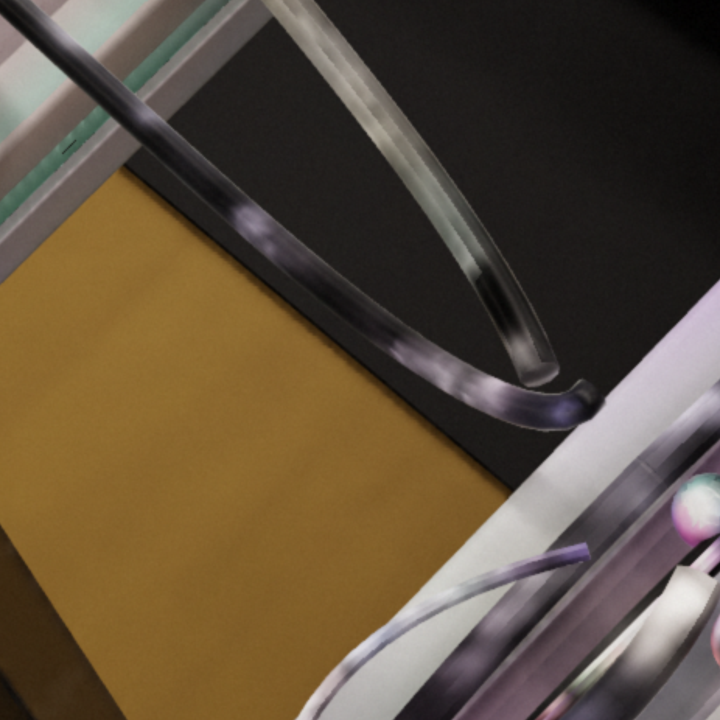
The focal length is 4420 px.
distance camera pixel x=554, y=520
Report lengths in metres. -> ~0.56 m
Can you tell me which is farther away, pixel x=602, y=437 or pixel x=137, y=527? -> pixel x=137, y=527
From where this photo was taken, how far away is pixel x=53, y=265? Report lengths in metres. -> ~1.45 m
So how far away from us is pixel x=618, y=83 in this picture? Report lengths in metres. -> ~1.44 m
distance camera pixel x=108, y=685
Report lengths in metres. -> ~1.38 m
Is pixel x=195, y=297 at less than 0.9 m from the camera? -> no
